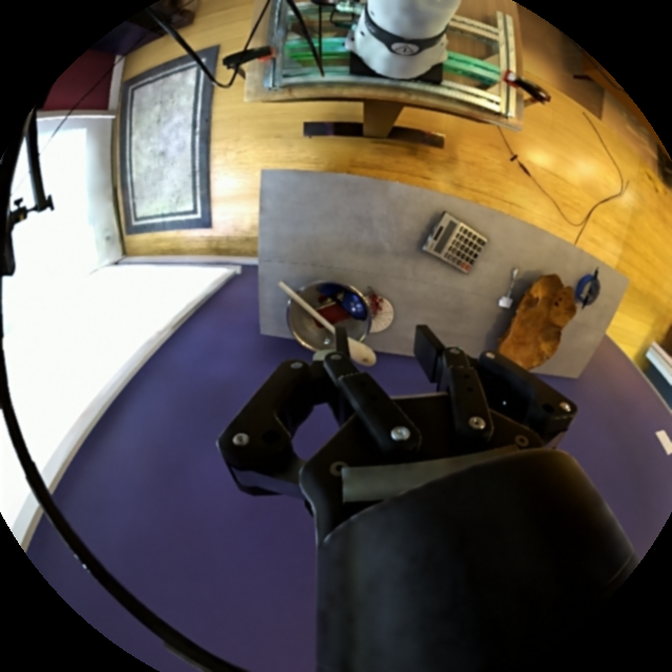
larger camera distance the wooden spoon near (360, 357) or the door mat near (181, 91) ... The door mat.
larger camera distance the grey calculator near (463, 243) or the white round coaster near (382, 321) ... The white round coaster.
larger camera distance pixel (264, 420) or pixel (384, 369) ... Pixel (384, 369).
